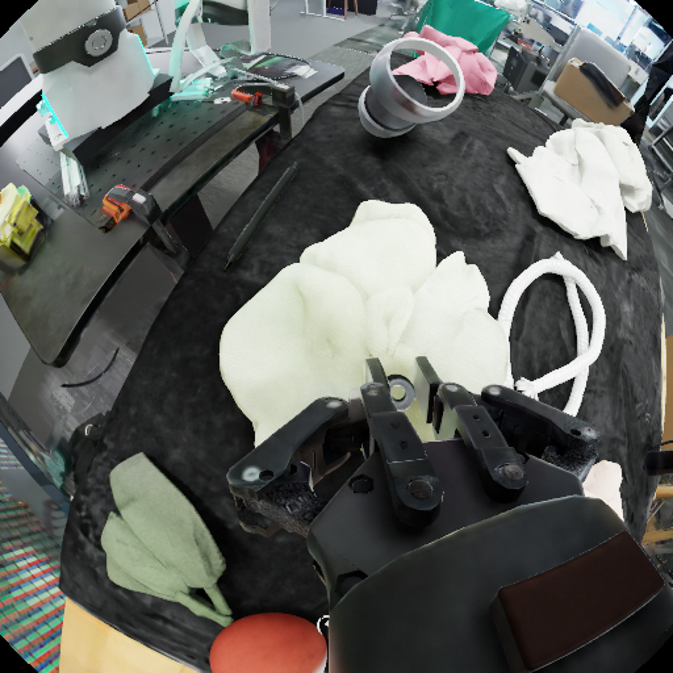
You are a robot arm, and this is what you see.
What's the left-right and up-down distance between where the gripper is pointing and the white towel seen at [590, 208]? Right 294 millimetres, up 147 millimetres
Using the camera on my hand, how far up or down is the controller seen at [396, 108] from where I point? Up 203 millimetres
What distance is the controller seen at [396, 108] from the camera at? 223 millimetres
how much to nudge the hand left or right for the controller seen at [396, 108] Right 21 millimetres
